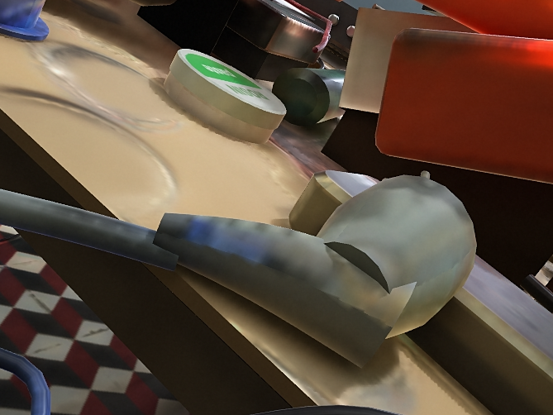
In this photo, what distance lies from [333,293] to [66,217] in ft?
0.223

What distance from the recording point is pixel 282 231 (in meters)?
0.158

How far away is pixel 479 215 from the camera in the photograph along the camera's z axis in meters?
0.330

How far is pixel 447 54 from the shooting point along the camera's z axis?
25.7cm

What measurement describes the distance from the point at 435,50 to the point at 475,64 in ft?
0.059

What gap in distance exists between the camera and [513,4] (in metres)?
0.270

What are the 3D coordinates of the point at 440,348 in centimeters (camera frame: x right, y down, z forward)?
(5.1, 4.3, 19.1)

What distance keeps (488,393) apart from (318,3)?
45.5 centimetres

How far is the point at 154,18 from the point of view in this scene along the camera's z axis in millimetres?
412

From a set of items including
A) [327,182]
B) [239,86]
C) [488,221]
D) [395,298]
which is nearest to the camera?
[395,298]

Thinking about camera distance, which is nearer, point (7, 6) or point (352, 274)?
point (352, 274)

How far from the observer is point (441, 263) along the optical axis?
0.522 ft

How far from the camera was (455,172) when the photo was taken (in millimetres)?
331

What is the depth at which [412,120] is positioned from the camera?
26.6 cm

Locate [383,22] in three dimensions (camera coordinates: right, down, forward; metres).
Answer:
(0.058, -0.100, 0.337)

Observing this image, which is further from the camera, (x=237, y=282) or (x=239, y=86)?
(x=239, y=86)

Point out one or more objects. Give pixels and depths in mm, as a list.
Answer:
- grey plug [401,227]: 157 mm
- flux tin [211,83]: 280 mm
